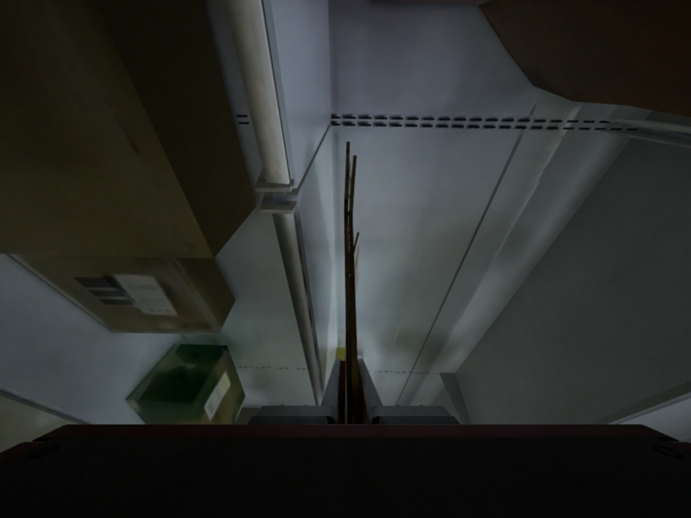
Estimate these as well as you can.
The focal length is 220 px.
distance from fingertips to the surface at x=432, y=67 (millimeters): 405
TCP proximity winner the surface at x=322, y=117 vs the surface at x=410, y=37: surface at x=322, y=117
